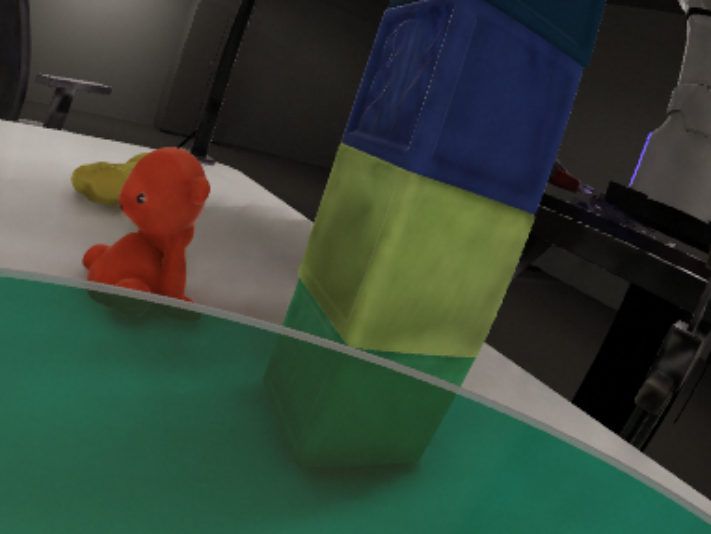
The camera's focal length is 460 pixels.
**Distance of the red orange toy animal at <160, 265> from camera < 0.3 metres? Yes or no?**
yes

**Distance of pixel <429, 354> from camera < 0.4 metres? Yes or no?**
yes

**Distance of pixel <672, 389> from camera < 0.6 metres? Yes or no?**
yes

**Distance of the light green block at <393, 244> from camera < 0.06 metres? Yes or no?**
no

